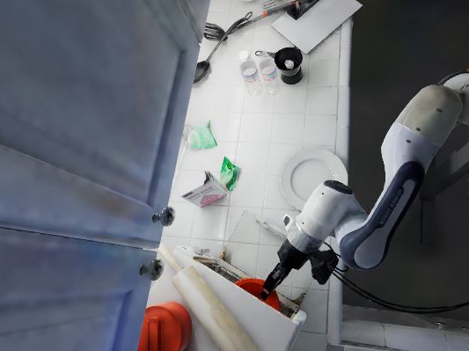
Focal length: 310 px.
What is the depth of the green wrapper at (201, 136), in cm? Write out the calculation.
Real size ≈ 8.4 cm
Endpoints: (188, 140), (212, 133)
Size in the image = √((212 − 188)² + (140 − 133)²) = 25 px
Distance from the camera = focal length × real size / size in the image = 310 × 8.4 / 25 = 104.2 cm
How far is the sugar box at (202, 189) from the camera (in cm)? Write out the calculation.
Real size ≈ 11.8 cm
Endpoints: (184, 198), (219, 181)
Size in the image = √((219 − 184)² + (198 − 181)²) = 39 px
Distance from the camera = focal length × real size / size in the image = 310 × 11.8 / 39 = 93.8 cm
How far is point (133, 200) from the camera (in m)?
0.42
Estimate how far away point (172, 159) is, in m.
0.52
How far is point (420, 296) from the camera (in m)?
1.70
